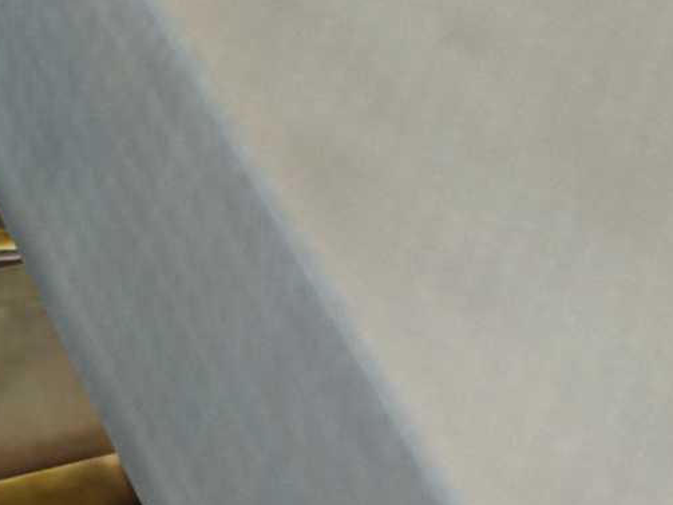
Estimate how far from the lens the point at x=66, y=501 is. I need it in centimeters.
27.5
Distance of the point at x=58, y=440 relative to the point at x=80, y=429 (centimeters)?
0.4
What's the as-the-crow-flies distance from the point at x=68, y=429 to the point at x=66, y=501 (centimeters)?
1.7
